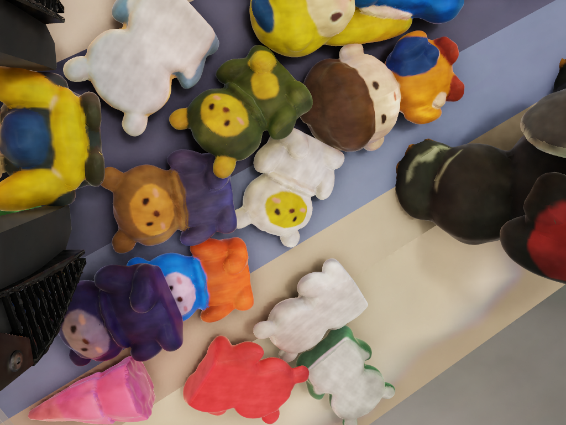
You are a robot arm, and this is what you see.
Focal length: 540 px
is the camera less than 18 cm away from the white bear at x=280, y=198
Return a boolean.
False
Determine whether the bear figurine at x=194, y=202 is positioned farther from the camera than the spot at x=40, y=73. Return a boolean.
True
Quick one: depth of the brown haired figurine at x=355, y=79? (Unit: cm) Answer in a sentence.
The brown haired figurine at x=355, y=79 is at a depth of 23.3 cm.
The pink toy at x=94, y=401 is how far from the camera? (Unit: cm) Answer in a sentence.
Relative to the camera, the pink toy at x=94, y=401 sits at a depth of 22.5 cm.
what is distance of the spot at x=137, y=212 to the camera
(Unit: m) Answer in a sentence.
The distance between the lens and the spot at x=137, y=212 is 0.222 m.
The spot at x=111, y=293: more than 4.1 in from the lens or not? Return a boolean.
True
